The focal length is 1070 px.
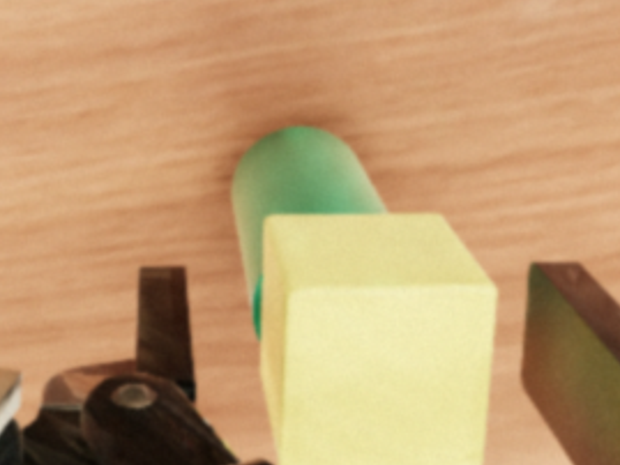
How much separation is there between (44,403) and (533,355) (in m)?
0.078

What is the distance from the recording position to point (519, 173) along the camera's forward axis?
244 millimetres

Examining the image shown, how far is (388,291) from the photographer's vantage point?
0.487 feet

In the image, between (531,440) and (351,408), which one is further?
(531,440)

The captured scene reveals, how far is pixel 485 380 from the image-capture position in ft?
0.508

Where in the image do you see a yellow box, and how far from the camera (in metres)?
(381, 376), 0.153 metres

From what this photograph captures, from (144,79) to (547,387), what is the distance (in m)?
0.107

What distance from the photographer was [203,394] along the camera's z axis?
25.4 centimetres

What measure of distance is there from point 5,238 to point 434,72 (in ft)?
0.332

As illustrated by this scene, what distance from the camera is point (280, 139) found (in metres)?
0.225

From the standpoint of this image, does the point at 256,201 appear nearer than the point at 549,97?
Yes

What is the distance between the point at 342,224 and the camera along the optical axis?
0.557 feet

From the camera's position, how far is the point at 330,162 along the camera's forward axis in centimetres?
21.0

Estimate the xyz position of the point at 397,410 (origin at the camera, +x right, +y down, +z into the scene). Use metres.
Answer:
(0.012, 0.024, 0.155)

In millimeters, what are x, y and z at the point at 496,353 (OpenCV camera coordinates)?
(43, 27, 260)

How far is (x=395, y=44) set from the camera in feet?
0.754

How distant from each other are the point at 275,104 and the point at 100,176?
0.042 meters
